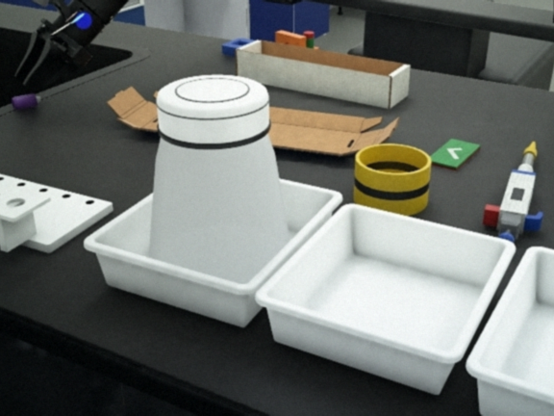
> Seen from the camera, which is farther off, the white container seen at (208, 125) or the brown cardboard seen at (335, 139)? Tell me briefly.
the brown cardboard
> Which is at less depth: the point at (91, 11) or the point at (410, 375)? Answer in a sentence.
I'd say the point at (410, 375).
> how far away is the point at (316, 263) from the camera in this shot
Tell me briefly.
Looks like 65.7 centimeters.
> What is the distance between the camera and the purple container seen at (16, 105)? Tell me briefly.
Somewhere near 107.8 centimeters.
